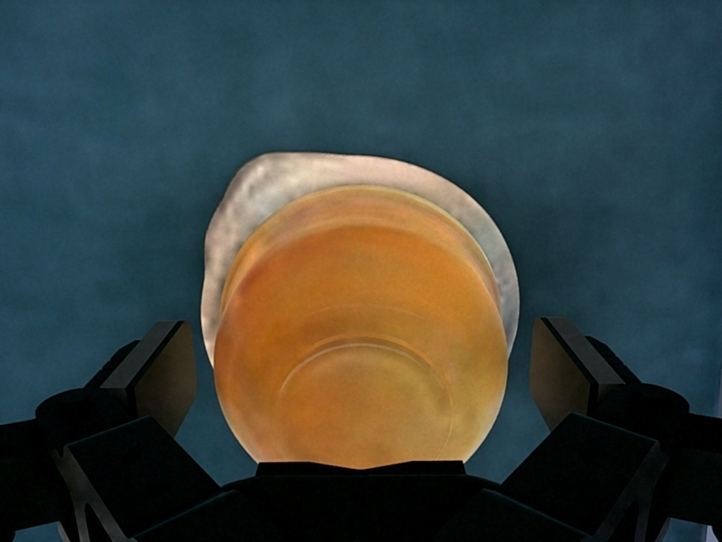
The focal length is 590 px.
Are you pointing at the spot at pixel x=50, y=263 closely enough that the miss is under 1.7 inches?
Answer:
No
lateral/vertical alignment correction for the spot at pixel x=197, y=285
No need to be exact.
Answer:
Shift it 2 inches to the left and 0 inches up.
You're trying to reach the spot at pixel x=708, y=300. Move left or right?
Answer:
right
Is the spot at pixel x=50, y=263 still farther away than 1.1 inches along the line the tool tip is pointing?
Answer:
No
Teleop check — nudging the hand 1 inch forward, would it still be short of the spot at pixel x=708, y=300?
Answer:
No
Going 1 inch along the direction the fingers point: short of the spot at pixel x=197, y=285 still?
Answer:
No
